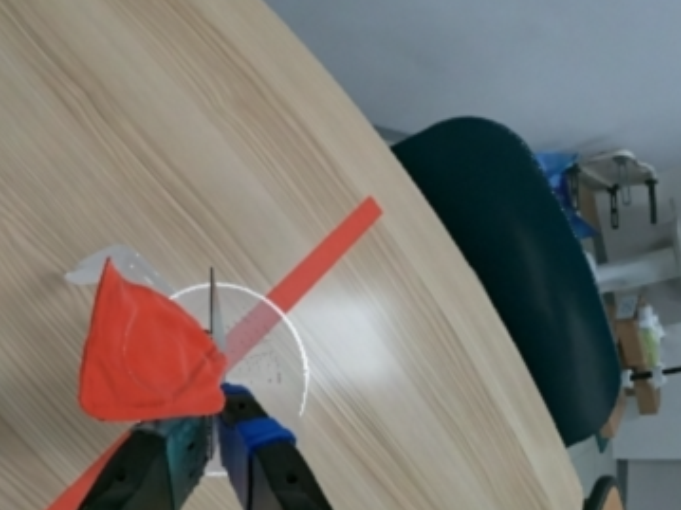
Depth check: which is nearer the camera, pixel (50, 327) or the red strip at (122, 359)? the red strip at (122, 359)
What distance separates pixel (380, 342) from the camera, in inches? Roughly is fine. 16 inches
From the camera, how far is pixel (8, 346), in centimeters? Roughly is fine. 23 centimeters
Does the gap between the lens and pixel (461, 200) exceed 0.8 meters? no
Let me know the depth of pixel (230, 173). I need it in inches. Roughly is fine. 14 inches
